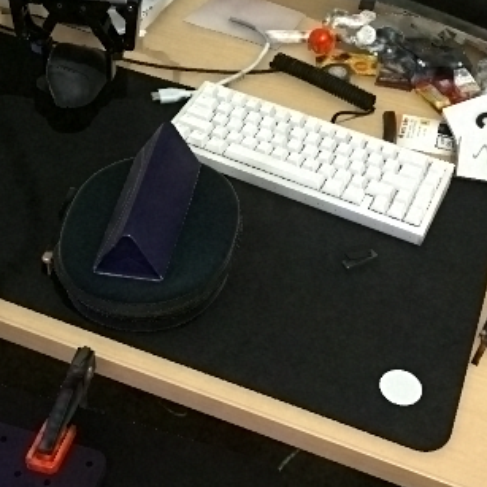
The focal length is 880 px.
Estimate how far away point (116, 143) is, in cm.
102.7
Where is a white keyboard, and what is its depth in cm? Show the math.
Position in the image: (308, 167)
Opposite edges: (179, 111), (439, 206)
Size in the image = sqrt((439 - 179)**2 + (206 - 111)**2) = 277 px
Actual size ~ 31.8 cm
Depth = focal length * actual size / size in the image = 880 * 31.8 / 277 = 101.0 cm
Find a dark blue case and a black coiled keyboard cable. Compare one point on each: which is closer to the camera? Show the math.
Dark blue case: pixel (151, 216), depth ~ 78.3 cm
Black coiled keyboard cable: pixel (287, 62), depth ~ 117.1 cm
Compare the depths: 78.3 < 117.1
Closer: dark blue case
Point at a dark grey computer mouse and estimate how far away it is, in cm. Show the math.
Position in the image: (75, 86)
Opposite edges: (43, 75), (106, 75)
Size in the image = 106 - 43 = 63 px
Actual size ~ 7.0 cm
Depth = focal length * actual size / size in the image = 880 * 7.0 / 63 = 97.8 cm
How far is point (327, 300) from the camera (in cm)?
86.5
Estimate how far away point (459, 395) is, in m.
0.791
